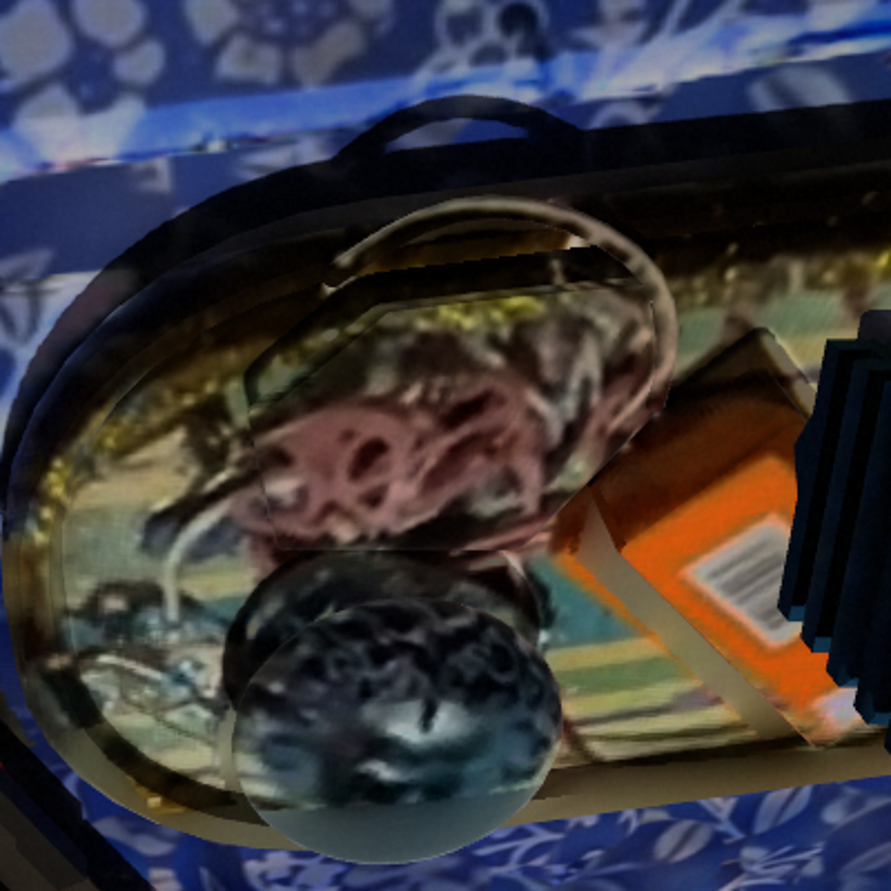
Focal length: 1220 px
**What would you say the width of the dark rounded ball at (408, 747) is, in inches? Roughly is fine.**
2 inches

